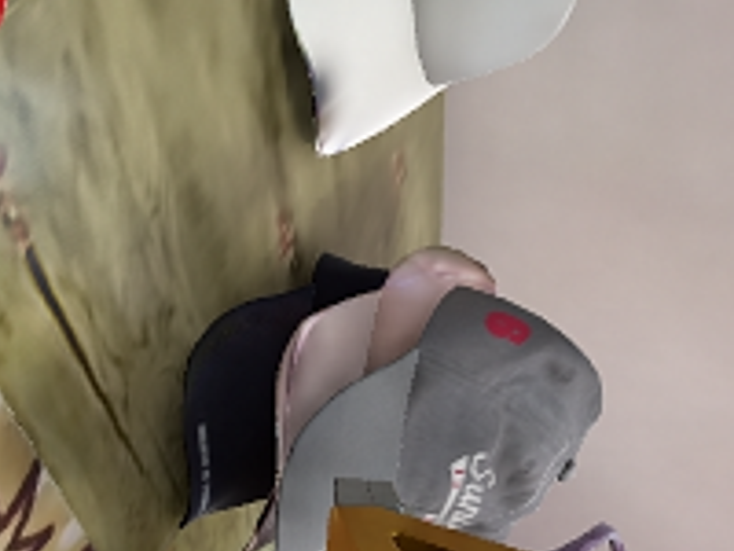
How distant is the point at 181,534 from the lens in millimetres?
562

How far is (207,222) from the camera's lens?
0.47 m

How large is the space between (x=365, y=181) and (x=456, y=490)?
24.4cm

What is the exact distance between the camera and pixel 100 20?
0.33 metres

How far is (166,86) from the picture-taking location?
391mm

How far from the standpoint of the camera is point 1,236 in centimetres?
31.4

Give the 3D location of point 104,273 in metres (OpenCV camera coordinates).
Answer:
(-0.126, -0.001, 0.389)

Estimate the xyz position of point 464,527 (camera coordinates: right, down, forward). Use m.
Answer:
(0.051, 0.159, 0.592)

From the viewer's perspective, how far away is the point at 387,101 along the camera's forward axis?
548mm

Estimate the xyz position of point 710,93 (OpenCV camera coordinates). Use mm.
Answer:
(229, -134, 710)

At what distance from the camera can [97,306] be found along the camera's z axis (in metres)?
0.39

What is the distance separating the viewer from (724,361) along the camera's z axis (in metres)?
0.90

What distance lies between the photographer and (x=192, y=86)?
412 millimetres
